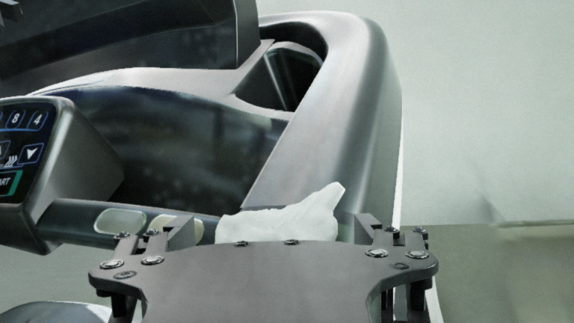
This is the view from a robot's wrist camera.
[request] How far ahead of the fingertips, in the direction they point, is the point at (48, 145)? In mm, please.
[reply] 208 millimeters
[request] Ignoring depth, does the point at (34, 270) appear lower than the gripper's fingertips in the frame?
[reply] Yes
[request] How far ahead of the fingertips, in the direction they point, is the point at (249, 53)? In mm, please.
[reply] 409 millimeters
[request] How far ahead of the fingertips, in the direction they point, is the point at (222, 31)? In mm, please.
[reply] 380 millimeters
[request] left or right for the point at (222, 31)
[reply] Left
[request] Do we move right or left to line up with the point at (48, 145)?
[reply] Left
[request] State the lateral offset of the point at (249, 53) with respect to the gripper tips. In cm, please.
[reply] Left by 5.0 centimeters
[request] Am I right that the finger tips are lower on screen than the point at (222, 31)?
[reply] Yes
